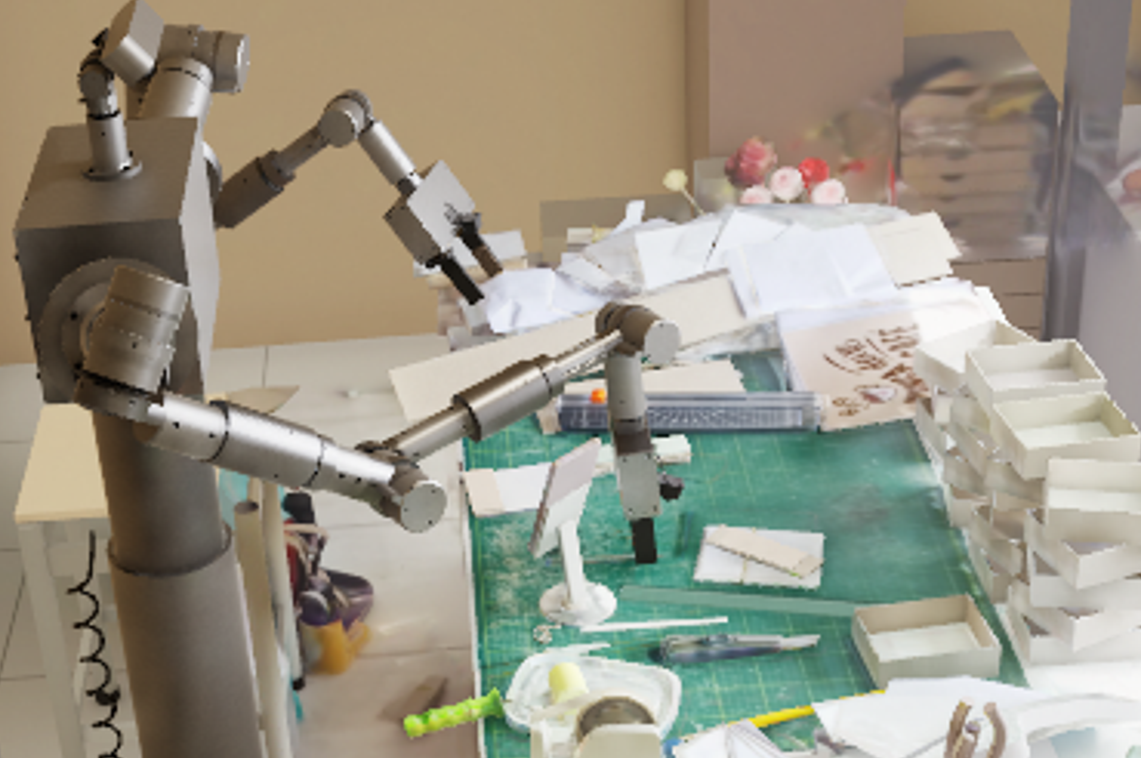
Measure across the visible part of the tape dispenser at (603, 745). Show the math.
Physical size: about 13.1 cm
Edge pixels: (530, 745), (659, 745)
Apparent size = 659 - 530 = 129 px
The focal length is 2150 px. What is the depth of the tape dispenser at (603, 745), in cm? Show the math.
Depth = focal length * physical size / apparent size = 2150 * 13.1 / 129 = 218.3 cm
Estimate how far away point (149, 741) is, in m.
2.74
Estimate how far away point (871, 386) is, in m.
2.89
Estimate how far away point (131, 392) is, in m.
2.04
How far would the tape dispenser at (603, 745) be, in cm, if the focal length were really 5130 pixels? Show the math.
Depth = focal length * physical size / apparent size = 5130 * 13.1 / 129 = 521.0 cm
